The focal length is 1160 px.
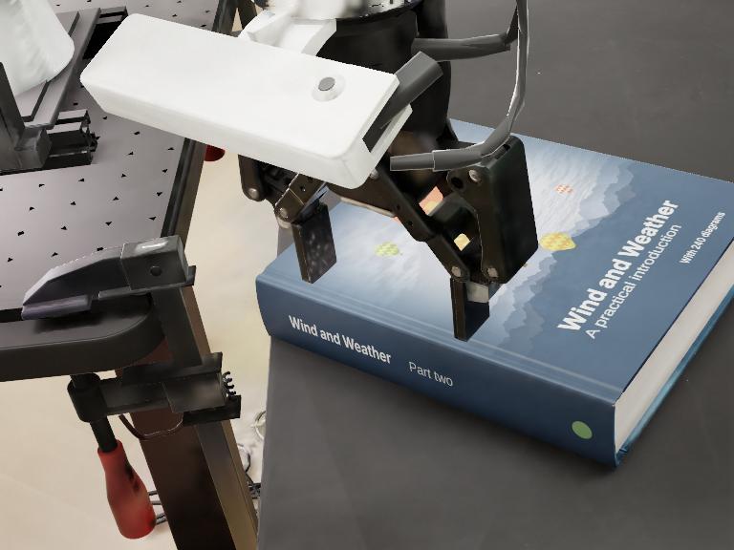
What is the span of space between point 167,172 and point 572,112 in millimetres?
312

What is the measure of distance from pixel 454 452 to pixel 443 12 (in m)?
0.256

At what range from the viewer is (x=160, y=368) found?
0.736m

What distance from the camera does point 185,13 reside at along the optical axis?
3.383ft

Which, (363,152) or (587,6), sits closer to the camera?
(363,152)

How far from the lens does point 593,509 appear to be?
57.7 cm

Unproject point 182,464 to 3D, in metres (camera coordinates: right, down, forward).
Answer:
(-0.174, 0.179, 1.089)

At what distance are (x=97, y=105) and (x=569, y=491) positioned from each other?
511mm

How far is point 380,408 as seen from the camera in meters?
0.656

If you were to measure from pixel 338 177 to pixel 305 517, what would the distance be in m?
0.270

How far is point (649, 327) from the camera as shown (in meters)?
0.612

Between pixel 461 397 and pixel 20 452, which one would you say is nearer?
pixel 461 397

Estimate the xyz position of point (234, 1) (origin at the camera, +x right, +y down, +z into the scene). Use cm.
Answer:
(-12.7, -26.2, 110.5)

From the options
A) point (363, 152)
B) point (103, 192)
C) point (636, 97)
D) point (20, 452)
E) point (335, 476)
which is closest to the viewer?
point (363, 152)

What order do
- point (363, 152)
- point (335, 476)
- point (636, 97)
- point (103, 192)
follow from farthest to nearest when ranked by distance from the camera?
point (636, 97)
point (103, 192)
point (335, 476)
point (363, 152)

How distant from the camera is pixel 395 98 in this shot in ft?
1.257

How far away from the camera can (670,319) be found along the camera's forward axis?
0.615m

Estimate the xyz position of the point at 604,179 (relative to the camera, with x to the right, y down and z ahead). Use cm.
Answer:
(15.0, -6.1, 72.9)

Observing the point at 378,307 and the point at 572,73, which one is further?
the point at 572,73

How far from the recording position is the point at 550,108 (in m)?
0.896

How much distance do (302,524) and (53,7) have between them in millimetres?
674

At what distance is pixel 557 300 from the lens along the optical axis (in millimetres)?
640

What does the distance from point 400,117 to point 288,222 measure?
17.8 centimetres
